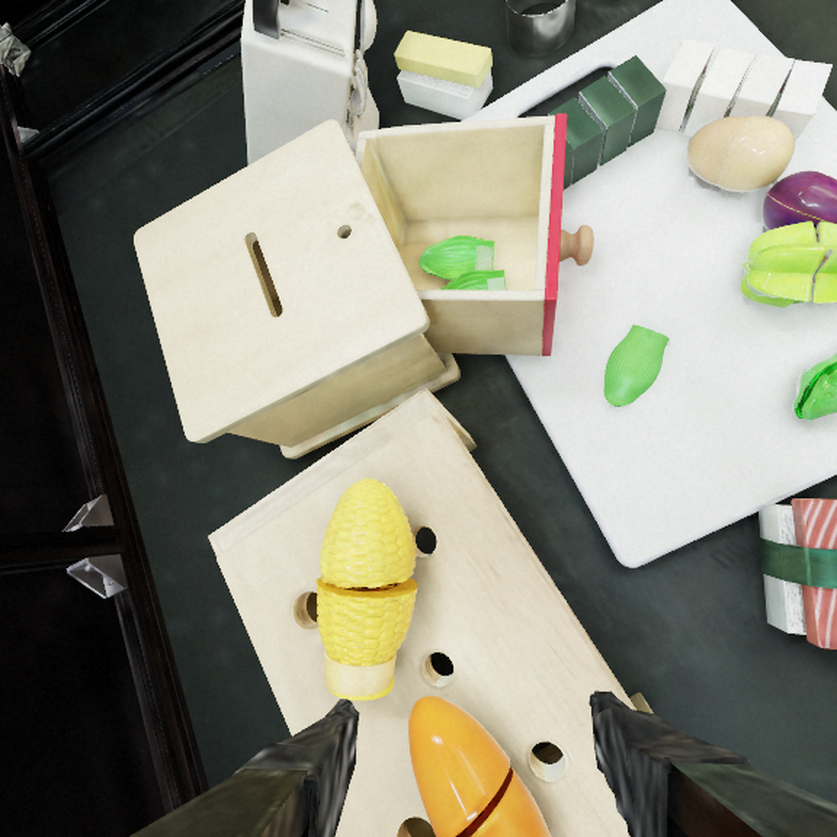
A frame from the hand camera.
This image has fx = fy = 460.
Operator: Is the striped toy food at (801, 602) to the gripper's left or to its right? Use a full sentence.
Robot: With respect to the fingers, the striped toy food at (801, 602) is located on the right.
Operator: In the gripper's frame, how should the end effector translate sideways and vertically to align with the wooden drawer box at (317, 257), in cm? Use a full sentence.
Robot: Aligning the claw with the wooden drawer box at (317, 257) in the end effector's frame takes 7.6 cm left and 13.2 cm up.
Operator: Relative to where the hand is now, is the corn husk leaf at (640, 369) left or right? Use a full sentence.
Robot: The corn husk leaf at (640, 369) lies to the gripper's right.
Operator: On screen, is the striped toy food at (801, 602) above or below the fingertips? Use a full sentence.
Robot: In the image, the striped toy food at (801, 602) is above the fingertips.
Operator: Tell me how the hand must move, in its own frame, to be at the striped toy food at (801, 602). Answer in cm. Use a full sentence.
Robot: The hand-frame displacement from the fingertips to the striped toy food at (801, 602) is 18.9 cm right, 5.6 cm down and 14.2 cm forward.
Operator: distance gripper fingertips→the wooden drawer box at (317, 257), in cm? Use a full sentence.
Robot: From the end effector fingertips to the wooden drawer box at (317, 257) it is 23.3 cm.
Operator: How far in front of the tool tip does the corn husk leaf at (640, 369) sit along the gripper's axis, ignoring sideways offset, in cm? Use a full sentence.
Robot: The axial distance from the jaws to the corn husk leaf at (640, 369) is 21.0 cm.
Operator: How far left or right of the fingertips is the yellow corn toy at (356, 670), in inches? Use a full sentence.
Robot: In the left-right direction, the yellow corn toy at (356, 670) is displaced from the claw by 1.5 in left.
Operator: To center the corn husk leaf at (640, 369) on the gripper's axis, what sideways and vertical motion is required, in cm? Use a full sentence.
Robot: The sideways and vertical offset from the gripper's axis to the corn husk leaf at (640, 369) is 12.4 cm right and 6.8 cm up.
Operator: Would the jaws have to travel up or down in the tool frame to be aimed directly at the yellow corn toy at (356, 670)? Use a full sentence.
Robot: In the gripper's frame, the vertical direction toward the yellow corn toy at (356, 670) is down.
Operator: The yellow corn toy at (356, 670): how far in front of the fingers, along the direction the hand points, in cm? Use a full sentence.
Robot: In the gripper's forward direction, the gap from the tips to the yellow corn toy at (356, 670) measures 5.8 cm.
